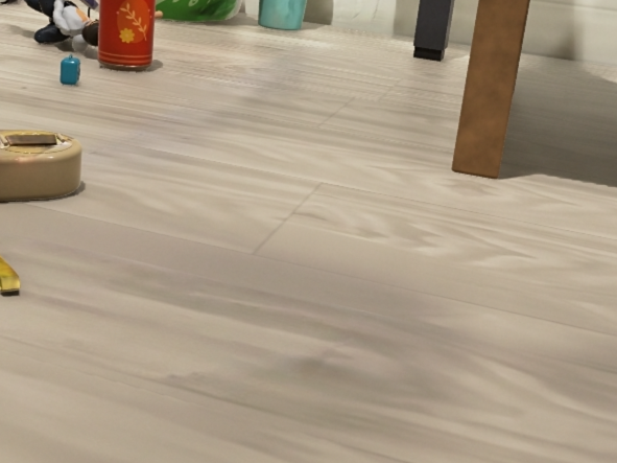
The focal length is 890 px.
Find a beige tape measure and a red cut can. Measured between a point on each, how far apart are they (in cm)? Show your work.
Beige tape measure: pixel (10, 167), depth ≈ 52.1 cm
Red cut can: pixel (137, 14), depth ≈ 91.0 cm
Gap in the image plane ≈ 14.5 cm
Depth gap = 91.0 - 52.1 = 38.9 cm
Distance = sqrt(gap in the image plane^2 + depth gap^2) = sqrt(14.5^2 + 38.9^2) = 41.5 cm
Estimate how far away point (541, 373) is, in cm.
39.3
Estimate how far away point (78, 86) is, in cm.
84.3
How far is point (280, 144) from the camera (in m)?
0.715
